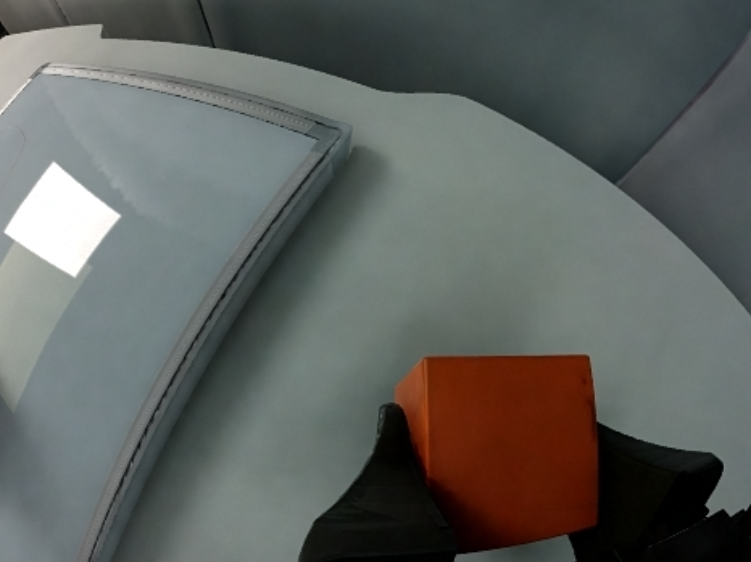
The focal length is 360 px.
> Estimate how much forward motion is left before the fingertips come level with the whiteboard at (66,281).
51 millimeters.
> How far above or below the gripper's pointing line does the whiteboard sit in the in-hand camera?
Up: 47 millimeters.
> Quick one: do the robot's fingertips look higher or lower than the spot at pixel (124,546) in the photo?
Higher.
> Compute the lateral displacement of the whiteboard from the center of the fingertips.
Left: 190 millimeters.
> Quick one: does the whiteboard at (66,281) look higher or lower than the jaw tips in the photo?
Higher.
